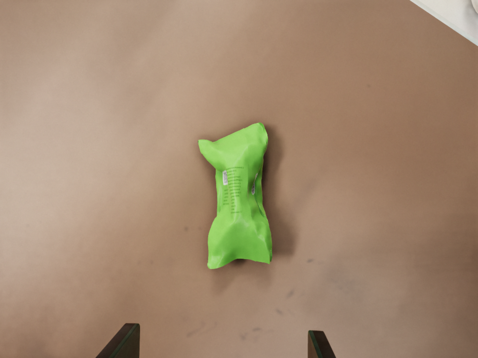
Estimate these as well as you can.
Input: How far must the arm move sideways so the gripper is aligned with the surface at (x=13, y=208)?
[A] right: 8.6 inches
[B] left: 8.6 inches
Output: B
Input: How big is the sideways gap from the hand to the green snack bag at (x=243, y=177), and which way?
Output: Right: 0.3 inches.
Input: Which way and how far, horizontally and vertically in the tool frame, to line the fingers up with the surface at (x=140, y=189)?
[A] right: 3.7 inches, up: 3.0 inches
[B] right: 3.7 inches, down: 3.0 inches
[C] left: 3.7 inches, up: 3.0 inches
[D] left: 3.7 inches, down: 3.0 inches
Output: C
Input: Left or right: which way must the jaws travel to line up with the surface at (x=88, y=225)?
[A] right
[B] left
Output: B
